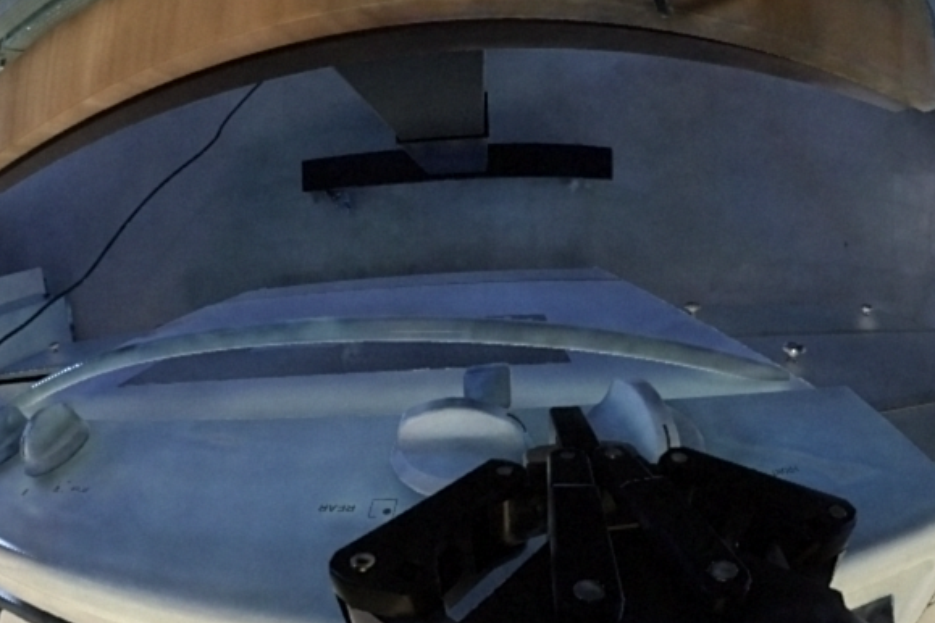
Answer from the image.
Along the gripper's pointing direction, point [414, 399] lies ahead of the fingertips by 3.9 inches.
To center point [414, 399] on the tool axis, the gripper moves 2.8 inches to the left and 1.0 inches down.
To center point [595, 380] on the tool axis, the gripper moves 1.7 inches to the right and 0.8 inches down.
